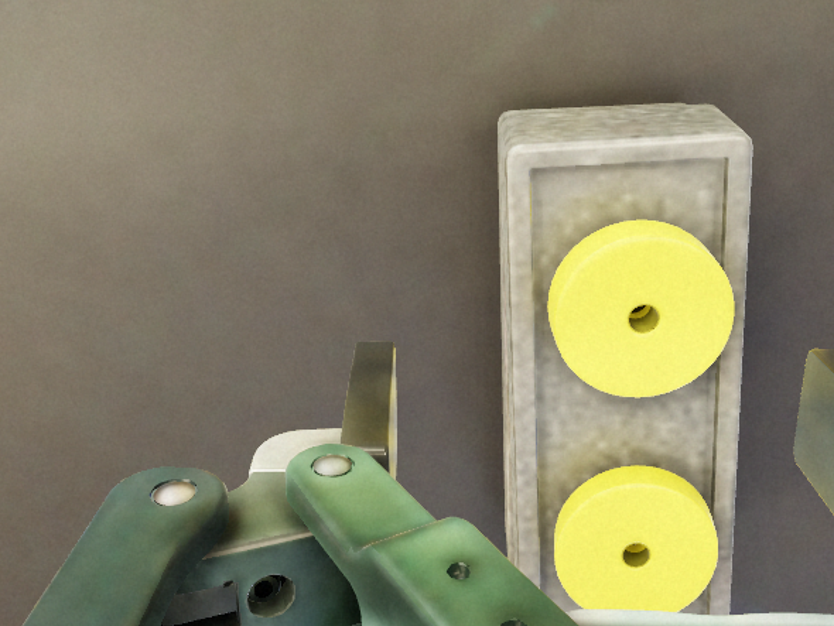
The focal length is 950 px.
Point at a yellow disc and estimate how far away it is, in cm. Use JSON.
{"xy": [674, 522], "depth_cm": 20.6}
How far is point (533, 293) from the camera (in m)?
0.203
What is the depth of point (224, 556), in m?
0.110
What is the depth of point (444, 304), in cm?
26.4
